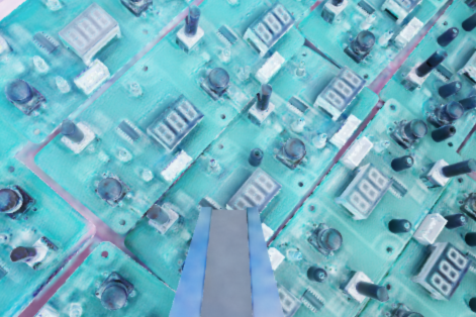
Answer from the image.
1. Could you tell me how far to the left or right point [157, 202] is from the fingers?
0.03 m left or so.
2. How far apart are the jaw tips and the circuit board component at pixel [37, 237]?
It's 0.08 m.
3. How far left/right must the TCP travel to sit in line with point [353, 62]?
Roughly 0.07 m right.
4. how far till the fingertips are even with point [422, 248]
Approximately 0.02 m.
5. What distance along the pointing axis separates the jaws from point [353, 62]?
It's 0.08 m.
